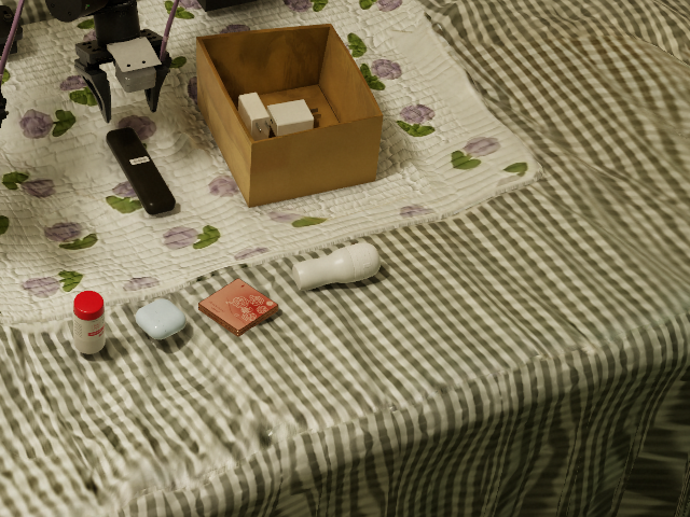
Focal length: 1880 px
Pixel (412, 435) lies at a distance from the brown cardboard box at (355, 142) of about 0.44 metres.
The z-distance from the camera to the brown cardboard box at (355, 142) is 2.42 metres.
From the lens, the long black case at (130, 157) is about 2.45 metres away.
